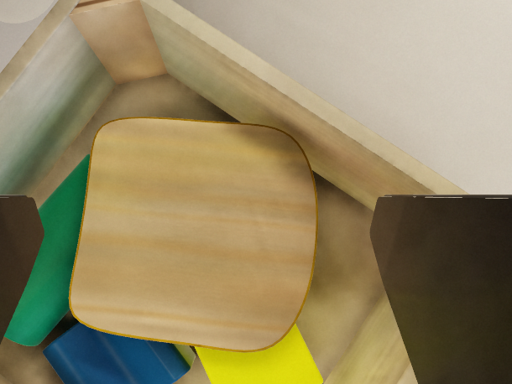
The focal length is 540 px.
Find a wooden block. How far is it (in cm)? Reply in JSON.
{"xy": [226, 205], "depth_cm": 15.4}
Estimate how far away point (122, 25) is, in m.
0.156
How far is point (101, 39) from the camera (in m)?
0.162
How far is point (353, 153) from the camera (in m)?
0.146
